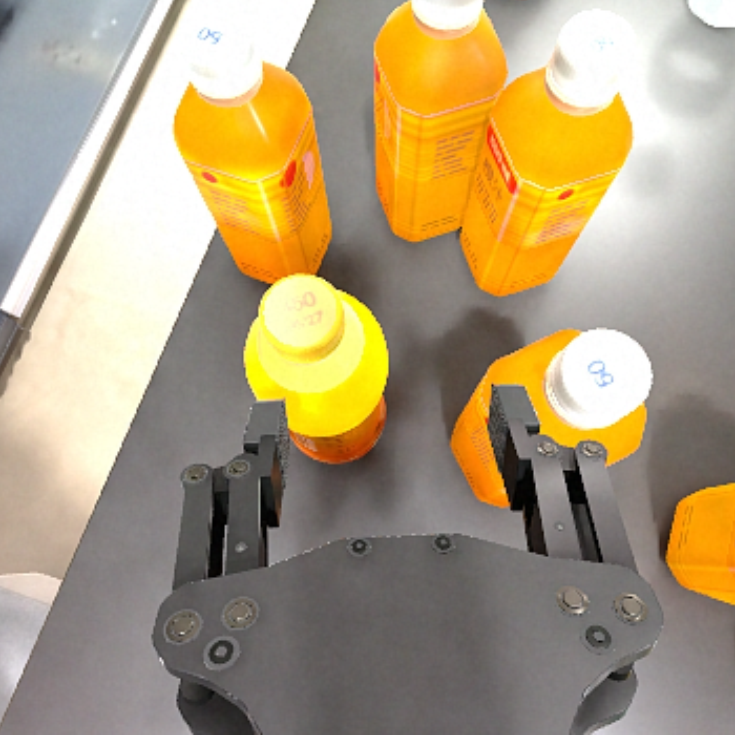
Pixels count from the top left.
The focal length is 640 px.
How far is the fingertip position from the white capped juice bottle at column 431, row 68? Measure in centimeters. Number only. 20.3
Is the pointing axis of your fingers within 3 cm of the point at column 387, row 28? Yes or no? no
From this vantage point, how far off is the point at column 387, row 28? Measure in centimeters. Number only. 32.2
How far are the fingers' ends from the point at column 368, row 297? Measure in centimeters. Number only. 28.6
